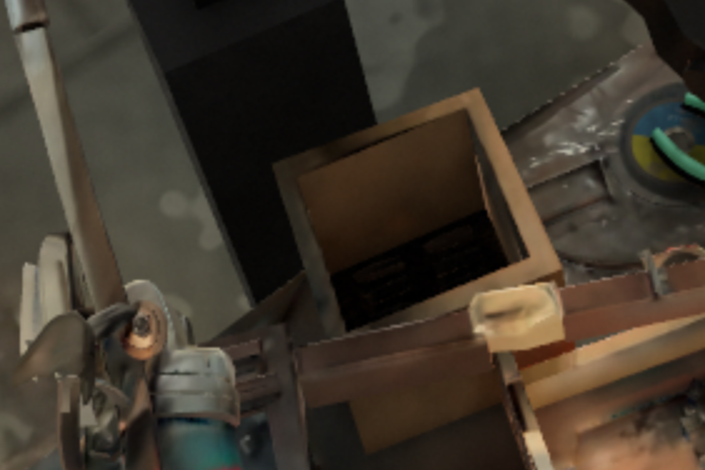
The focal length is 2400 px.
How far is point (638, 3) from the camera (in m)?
1.394
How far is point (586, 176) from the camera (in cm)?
164.1
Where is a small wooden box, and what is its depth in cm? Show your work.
Position in the image: (328, 201)
Endpoints: (302, 259), (524, 185)
Size in pixels = sqrt((524 - 302)^2 + (259 - 185)^2) = 234 px
True size: about 14.5 cm
Depth = focal length * true size / size in pixels = 2400 * 14.5 / 234 = 148.7 cm
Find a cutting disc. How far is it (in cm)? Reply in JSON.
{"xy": [651, 106], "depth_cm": 167.7}
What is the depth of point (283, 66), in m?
1.775
